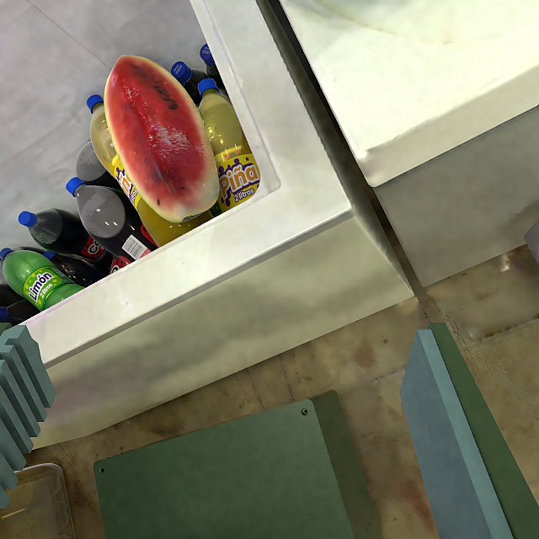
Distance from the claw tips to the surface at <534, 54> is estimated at twenty-seven centimetres.
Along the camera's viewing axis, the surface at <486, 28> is twenty-seven centimetres out.
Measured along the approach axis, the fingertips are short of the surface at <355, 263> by thirty-four centimetres.
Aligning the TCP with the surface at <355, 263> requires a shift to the right.
